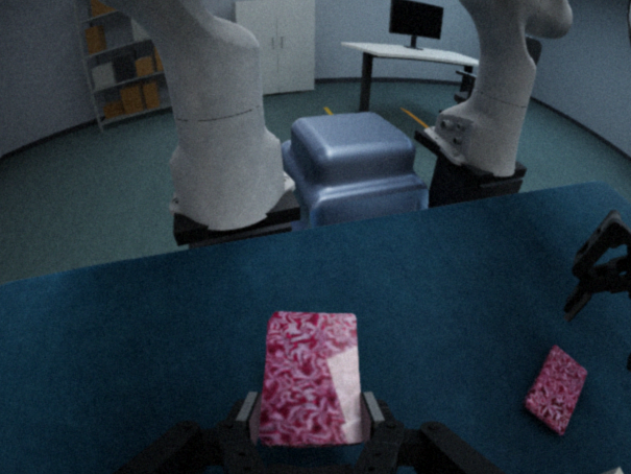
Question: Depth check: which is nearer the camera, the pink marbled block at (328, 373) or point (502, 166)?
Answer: pink marbled block at (328, 373)

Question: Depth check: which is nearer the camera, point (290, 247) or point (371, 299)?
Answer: point (371, 299)

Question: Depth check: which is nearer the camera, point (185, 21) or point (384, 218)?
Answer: point (185, 21)

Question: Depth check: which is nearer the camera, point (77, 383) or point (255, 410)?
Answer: point (255, 410)

